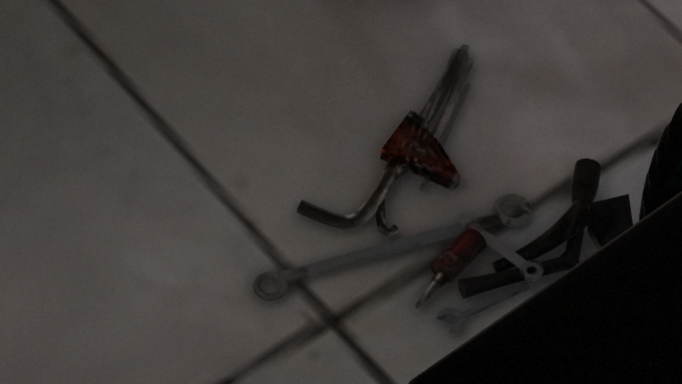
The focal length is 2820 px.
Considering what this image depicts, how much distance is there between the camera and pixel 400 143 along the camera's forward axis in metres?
2.378

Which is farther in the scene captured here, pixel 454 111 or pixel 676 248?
pixel 454 111

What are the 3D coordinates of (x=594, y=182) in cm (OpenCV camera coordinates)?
(21.2, -0.8, 236.4)

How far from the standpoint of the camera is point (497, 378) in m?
1.132

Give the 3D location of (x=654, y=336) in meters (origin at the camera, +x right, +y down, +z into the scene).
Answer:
(0.128, 0.059, 1.152)

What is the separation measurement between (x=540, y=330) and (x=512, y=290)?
1.162 m

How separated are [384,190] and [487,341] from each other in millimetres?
1203

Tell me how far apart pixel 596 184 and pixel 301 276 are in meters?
0.266

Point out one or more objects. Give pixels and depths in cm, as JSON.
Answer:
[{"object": "long silver combination wrench", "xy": [330, 263], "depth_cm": 230.6}, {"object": "black angular block", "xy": [600, 224], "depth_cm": 232.1}, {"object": "small silver wrench", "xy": [462, 316], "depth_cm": 228.4}]

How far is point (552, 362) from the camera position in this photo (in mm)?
1140

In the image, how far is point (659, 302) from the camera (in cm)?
116.3

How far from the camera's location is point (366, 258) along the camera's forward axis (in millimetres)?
2314

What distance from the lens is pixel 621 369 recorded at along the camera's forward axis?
114.0 cm

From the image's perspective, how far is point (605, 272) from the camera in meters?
1.172

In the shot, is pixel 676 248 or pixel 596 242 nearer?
pixel 676 248

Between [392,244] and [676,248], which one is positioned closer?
[676,248]

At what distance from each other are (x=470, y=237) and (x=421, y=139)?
0.371 ft

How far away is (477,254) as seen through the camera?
2317mm
